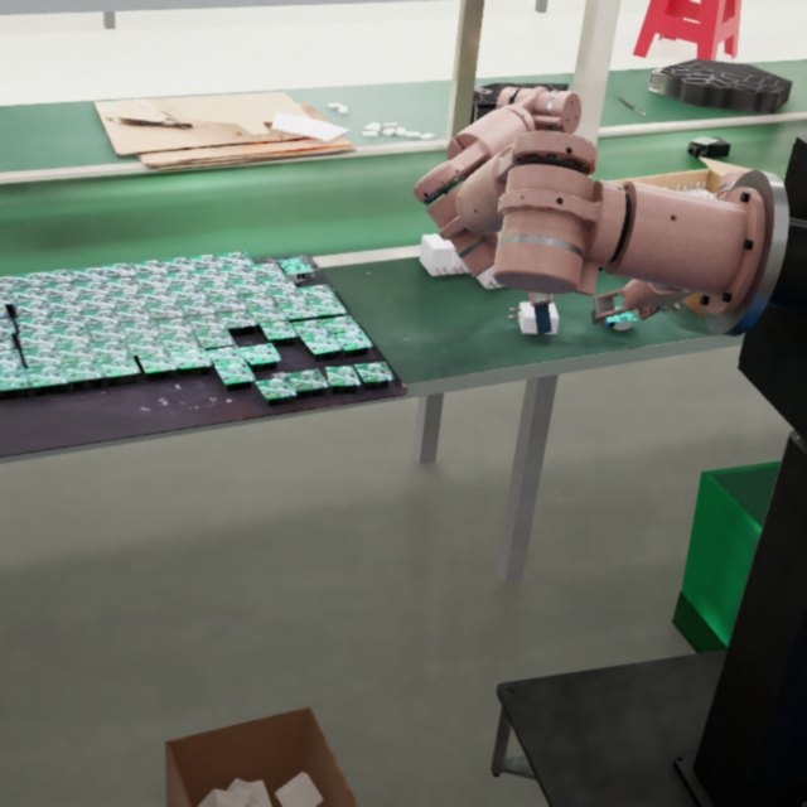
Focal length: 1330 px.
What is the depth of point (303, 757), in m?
2.044
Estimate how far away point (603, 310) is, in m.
1.929
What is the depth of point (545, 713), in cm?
194.7
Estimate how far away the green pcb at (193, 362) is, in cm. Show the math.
Actual size ≈ 4.6 cm
Edge pixels: (176, 365), (210, 361)
Size in pixels = √((210 - 176)² + (365 - 361)²) = 34 px
Depth = focal length · actual size / size in pixels = 1330 · 4.6 / 34 = 179.9 cm
